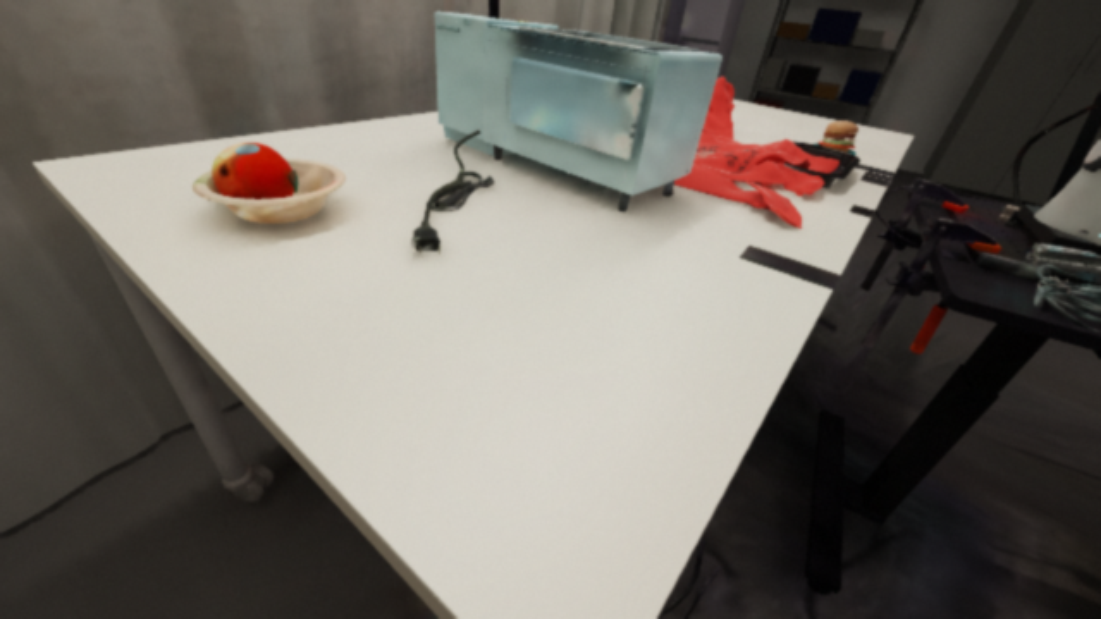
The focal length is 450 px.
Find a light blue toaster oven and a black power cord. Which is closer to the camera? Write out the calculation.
Light blue toaster oven: at (621, 122), depth ≈ 58.1 cm
Black power cord: at (424, 238), depth ≈ 49.9 cm
Compare the depths: 49.9 < 58.1
Answer: black power cord
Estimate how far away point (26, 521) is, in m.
0.974
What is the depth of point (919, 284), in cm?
75.7
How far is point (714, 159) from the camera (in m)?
0.887
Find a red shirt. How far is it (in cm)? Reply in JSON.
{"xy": [766, 169], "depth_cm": 81.8}
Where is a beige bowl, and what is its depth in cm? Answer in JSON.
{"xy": [264, 212], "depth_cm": 50.1}
